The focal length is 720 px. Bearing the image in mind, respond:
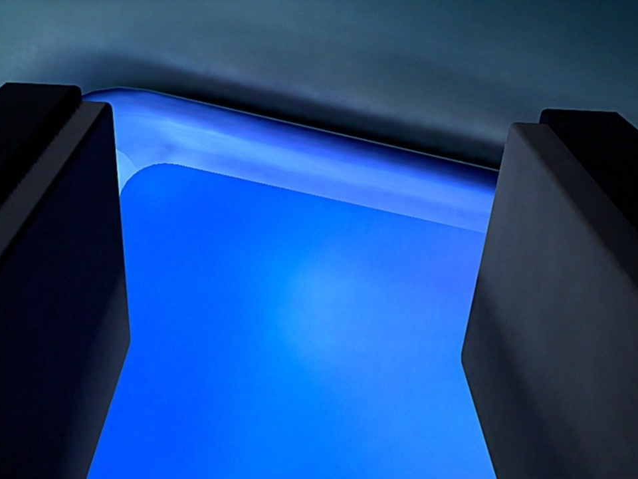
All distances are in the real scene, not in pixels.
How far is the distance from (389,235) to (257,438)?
77 millimetres

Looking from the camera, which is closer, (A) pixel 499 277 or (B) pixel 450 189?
(A) pixel 499 277

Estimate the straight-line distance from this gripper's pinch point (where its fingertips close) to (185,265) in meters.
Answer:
0.139

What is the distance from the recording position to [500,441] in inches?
2.44

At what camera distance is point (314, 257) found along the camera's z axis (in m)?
0.204

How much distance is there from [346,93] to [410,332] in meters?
0.072

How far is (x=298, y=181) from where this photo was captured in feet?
0.643

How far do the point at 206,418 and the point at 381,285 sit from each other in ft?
0.227

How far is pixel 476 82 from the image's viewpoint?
192 millimetres

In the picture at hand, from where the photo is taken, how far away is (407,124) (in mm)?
195

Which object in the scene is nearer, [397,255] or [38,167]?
[38,167]

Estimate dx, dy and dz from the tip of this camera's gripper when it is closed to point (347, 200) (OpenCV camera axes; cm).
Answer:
(1.0, -1.1, 12.9)

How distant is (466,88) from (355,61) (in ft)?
0.099

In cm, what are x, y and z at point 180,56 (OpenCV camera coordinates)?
(-3.6, -4.8, 18.6)

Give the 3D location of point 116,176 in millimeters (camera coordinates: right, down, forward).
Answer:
(-18, -6, 65)

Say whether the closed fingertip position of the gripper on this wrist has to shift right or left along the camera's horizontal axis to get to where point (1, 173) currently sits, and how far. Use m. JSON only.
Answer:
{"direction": "left", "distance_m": 0.019}

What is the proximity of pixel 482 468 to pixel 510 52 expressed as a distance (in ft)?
0.419

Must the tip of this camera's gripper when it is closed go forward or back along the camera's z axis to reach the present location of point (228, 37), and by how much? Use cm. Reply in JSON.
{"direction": "forward", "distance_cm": 11.6}

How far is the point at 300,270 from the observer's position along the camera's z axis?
0.674 ft

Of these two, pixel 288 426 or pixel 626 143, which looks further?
pixel 288 426

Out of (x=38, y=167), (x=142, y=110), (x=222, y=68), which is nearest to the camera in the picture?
(x=38, y=167)

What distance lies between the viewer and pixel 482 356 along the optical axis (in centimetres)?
6.8

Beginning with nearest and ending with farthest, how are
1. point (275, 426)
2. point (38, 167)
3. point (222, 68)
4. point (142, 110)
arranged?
1. point (38, 167)
2. point (142, 110)
3. point (222, 68)
4. point (275, 426)

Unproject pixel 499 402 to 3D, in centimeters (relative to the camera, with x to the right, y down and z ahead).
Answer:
(1.6, 1.4, 6.3)

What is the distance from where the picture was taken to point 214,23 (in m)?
0.184

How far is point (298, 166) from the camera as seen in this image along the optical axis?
0.616ft

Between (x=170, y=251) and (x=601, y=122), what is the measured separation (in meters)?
0.156
